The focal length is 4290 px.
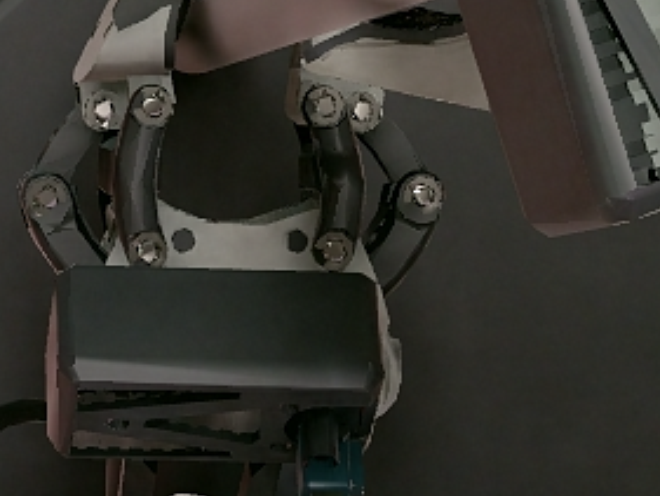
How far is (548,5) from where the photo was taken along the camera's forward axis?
0.588m

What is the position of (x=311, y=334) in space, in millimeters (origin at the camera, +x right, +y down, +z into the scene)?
(-4, 18, 883)

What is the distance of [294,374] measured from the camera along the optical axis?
87.8 cm

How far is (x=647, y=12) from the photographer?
1.948ft

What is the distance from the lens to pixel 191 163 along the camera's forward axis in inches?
43.53

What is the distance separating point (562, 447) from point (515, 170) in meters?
0.534

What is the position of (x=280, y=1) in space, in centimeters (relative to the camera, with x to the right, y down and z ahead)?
(-0.9, -4.7, 82.3)

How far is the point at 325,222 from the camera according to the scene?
0.976 metres

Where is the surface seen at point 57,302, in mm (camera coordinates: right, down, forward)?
(-56, 11, 884)

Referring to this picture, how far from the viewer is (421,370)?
112.6 centimetres

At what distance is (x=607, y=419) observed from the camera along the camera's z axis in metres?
1.138

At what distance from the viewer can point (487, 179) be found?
1122 millimetres

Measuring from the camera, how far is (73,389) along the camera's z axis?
874 millimetres
